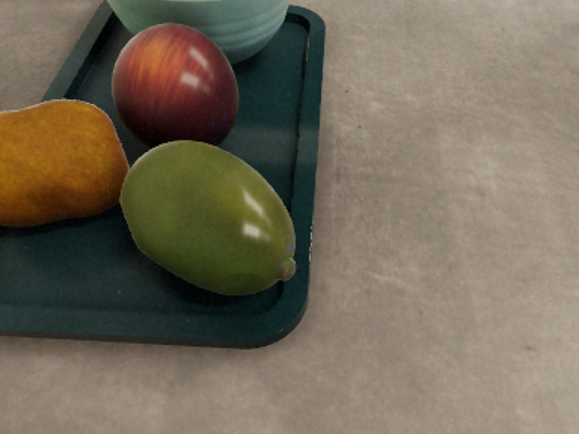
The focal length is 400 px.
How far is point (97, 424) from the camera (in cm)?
15.7
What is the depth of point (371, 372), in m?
0.176
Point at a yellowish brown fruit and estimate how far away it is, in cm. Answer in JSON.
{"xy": [9, 183], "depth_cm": 16.2}
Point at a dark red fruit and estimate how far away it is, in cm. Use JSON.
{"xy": [163, 64], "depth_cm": 18.1}
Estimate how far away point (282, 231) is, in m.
0.155
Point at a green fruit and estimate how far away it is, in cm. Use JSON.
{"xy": [205, 235], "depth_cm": 14.6}
